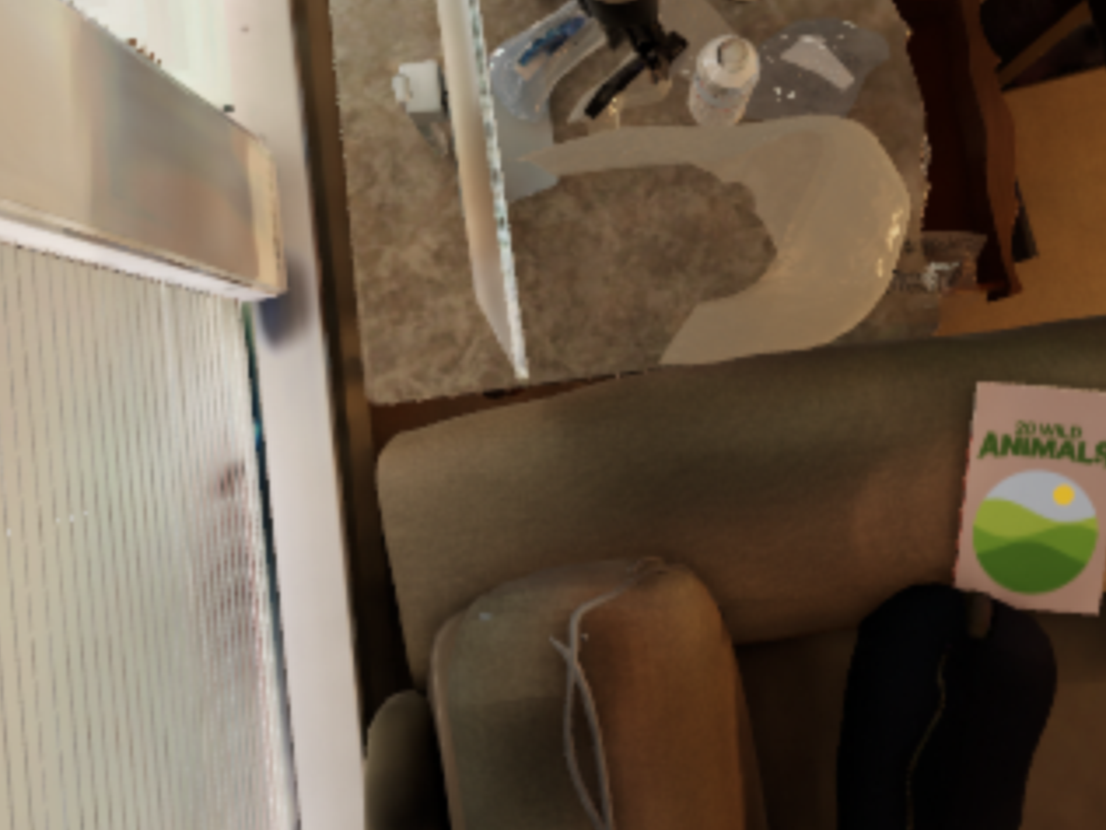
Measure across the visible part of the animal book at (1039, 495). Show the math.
Physical size ≈ 23.0 cm
Edges: (1025, 608), (1053, 385)
Apparent size = √((1053 - 1025)² + (608 - 385)²) = 225 px
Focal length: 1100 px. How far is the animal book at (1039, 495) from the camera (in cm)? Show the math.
Depth = focal length × physical size / apparent size = 1100 × 23.0 / 225 = 112.4 cm
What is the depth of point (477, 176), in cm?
89.6
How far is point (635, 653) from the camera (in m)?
0.905
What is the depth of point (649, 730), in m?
0.914
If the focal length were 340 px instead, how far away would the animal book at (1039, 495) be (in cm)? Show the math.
Depth = focal length × physical size / apparent size = 340 × 23.0 / 225 = 34.8 cm
